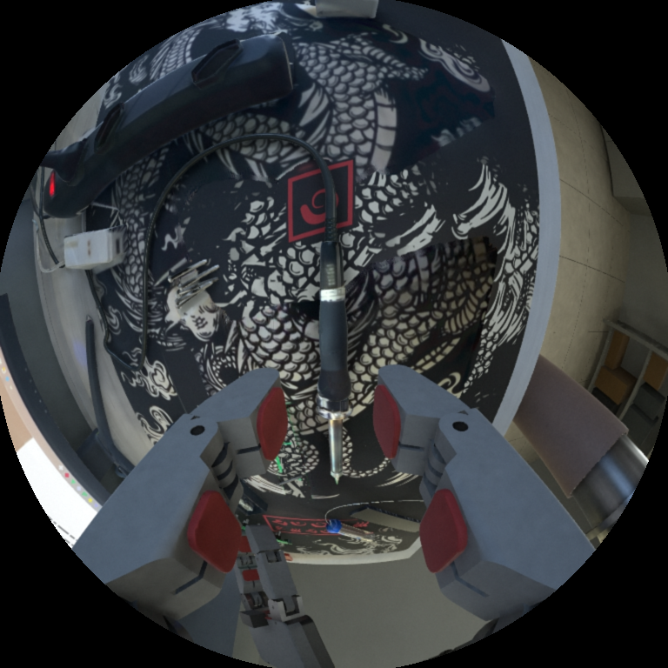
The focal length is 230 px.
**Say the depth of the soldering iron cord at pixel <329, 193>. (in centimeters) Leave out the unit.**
11.4

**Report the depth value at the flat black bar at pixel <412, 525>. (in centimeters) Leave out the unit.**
27.2

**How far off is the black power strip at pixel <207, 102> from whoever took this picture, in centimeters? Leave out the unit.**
7.2

